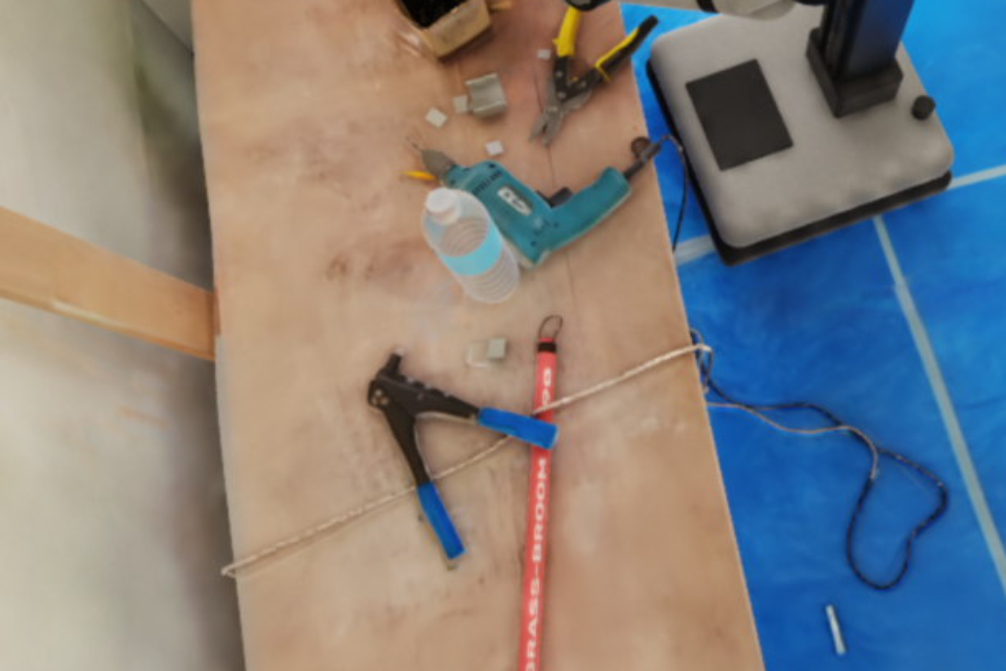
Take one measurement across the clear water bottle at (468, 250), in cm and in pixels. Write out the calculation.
Actual size ≈ 7.1 cm
Endpoints: (446, 266), (497, 230)
Apparent size = √((497 - 446)² + (266 - 230)²) = 62 px
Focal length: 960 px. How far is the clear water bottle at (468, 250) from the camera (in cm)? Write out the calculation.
Depth = focal length × actual size / apparent size = 960 × 7.1 / 62 = 109.9 cm
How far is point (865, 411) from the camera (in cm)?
189.9
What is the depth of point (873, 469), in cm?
185.5
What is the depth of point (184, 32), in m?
2.147
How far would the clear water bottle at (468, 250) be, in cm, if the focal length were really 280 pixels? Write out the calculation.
Depth = focal length × actual size / apparent size = 280 × 7.1 / 62 = 32.1 cm
